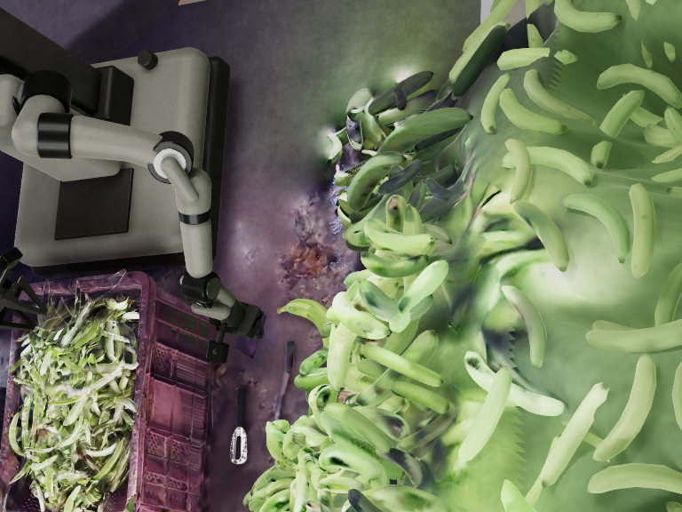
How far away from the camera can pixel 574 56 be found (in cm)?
240.5

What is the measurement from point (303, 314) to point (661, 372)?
1.169 metres

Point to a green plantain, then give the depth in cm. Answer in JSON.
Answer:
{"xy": [303, 309], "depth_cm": 295.8}

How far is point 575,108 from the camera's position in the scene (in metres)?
2.353

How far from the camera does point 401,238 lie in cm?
225.5

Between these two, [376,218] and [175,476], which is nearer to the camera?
[376,218]

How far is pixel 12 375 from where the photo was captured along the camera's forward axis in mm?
2949

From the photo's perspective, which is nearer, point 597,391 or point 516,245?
point 597,391

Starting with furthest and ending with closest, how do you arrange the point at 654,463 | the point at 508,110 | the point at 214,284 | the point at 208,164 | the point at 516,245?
1. the point at 208,164
2. the point at 214,284
3. the point at 508,110
4. the point at 516,245
5. the point at 654,463

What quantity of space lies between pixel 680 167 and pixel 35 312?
117.7cm

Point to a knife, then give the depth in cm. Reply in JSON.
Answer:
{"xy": [290, 348], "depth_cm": 297.5}

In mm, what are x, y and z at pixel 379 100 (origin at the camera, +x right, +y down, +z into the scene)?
(79, -316, 2804)

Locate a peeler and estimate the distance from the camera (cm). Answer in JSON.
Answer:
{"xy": [241, 432], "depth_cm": 297.7}

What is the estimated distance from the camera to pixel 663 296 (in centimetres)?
200.6

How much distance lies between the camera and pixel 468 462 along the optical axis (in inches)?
80.91

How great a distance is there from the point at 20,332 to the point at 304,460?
33.97 inches

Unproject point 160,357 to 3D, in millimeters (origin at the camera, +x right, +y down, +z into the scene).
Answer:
(-379, 213, 2888)

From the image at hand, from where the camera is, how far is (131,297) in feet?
9.671

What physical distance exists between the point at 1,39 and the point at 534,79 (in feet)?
3.632

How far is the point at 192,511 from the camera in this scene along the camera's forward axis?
9.675 feet

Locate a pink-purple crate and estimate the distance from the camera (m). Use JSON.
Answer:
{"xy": [150, 492], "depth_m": 2.810}
